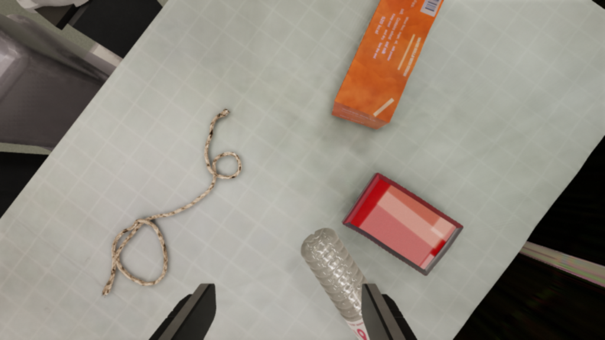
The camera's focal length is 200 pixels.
Q1. What is the distance that the fingertips are from the curled beige rope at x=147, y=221, in m?
A1. 0.307 metres

Q2. What move in the plane at right angles to the fingers makes the tool tip face the orange cardboard box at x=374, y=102 head-on, in m?
A2. right by 0.108 metres / up by 0.151 metres

Q3. Using the camera on my hand, how far up or down is the surface at x=361, y=84 from where I point, in m?
A3. up by 0.176 metres

Q4. Would the orange cardboard box remain out ahead of the end effector after it moves 0.3 metres forward? (Y/N)
A4. N

Q5. The surface at x=205, y=215 is on the left or the right of the end effector?
A5. left

Q6. Still short of the surface at x=361, y=84 after the jaws advance 0.3 metres straight ahead? (Y/N)
A6. N

Q7. What is the lateral distance, with direction, from the gripper tips to the surface at x=361, y=84, in m?
A7. right by 0.090 metres

